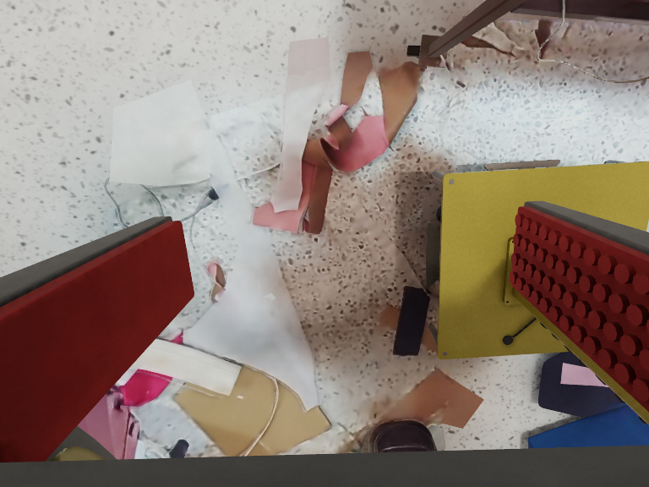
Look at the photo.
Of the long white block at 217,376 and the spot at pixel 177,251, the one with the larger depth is the long white block at 217,376.
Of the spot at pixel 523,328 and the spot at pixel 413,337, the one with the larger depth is the spot at pixel 413,337.
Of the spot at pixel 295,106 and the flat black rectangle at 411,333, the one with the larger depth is the flat black rectangle at 411,333.
